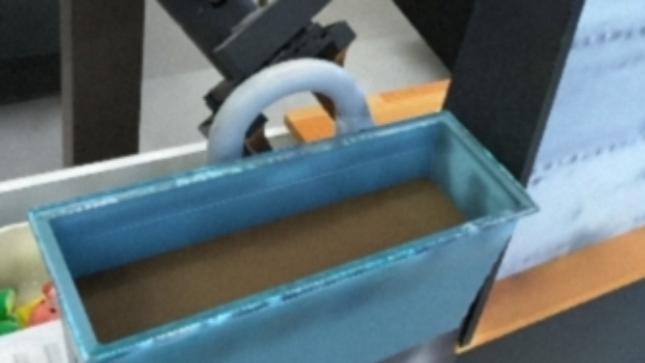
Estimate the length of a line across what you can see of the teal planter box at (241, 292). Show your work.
True span ≈ 25.9 cm
Opposite edges: (63, 343), (540, 209)
Span in the image = √((540 − 63)² + (343 − 209)²) = 495 px
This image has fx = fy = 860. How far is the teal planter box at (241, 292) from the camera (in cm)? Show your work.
Depth = focal length × true span ÷ span in the image = 860 × 25.9 ÷ 495 = 45.0 cm
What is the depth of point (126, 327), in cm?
43.2
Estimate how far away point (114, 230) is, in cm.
45.2
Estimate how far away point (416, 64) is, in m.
2.047
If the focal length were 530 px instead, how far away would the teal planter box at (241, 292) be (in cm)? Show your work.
Depth = focal length × true span ÷ span in the image = 530 × 25.9 ÷ 495 = 27.7 cm
